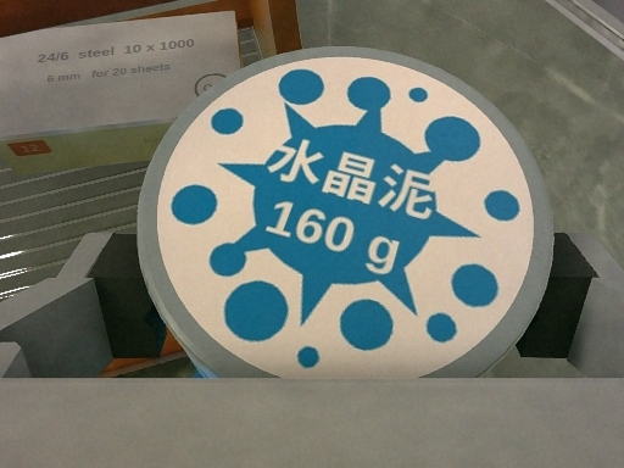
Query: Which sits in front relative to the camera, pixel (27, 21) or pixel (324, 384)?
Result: Pixel (324, 384)
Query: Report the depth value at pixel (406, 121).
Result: 93 millimetres
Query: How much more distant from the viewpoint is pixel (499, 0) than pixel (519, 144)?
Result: 251 millimetres
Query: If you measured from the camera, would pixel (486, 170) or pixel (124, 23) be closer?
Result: Pixel (486, 170)
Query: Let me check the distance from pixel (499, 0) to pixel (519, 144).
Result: 292 millimetres
